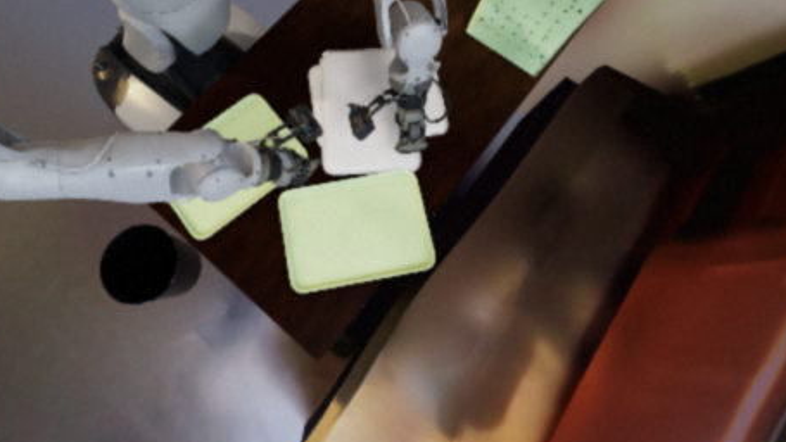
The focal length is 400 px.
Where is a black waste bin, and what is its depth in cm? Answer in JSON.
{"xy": [147, 249], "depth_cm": 155.3}
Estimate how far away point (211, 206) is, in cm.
87.1
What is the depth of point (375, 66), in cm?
92.1
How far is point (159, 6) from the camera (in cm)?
79.3
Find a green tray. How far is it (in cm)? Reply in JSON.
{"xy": [354, 220], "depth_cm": 85.6}
